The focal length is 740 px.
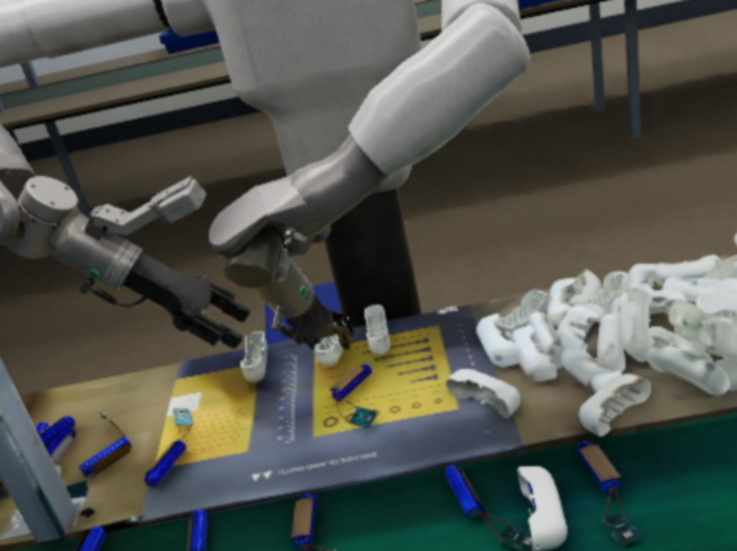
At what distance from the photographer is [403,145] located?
75.1cm

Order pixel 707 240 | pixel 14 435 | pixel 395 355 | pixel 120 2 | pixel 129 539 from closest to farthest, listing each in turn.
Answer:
pixel 14 435 < pixel 129 539 < pixel 120 2 < pixel 395 355 < pixel 707 240

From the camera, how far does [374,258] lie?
1.114 m

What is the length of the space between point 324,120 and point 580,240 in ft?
6.428

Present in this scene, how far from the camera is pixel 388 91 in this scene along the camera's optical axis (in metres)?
0.744

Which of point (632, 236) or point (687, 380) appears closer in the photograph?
point (687, 380)

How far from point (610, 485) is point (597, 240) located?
208.0cm

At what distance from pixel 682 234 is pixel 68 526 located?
235.3 cm

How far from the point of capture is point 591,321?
101.7 centimetres

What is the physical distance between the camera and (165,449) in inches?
36.96

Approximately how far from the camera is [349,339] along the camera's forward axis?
1013mm

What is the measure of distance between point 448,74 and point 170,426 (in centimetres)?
60.5

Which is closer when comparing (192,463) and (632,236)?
(192,463)

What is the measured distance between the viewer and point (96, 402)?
1092 mm

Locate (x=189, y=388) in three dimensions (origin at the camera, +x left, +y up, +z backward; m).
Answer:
(0.262, -0.165, -1.077)

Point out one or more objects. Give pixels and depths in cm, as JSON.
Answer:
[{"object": "white casing", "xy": [527, 353], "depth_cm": 94.9}, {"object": "battery", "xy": [605, 470], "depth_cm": 78.1}]

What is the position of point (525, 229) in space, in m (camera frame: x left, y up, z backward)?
(-0.618, 0.181, -2.914)

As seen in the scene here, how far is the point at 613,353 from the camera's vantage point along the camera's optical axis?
91.5 cm
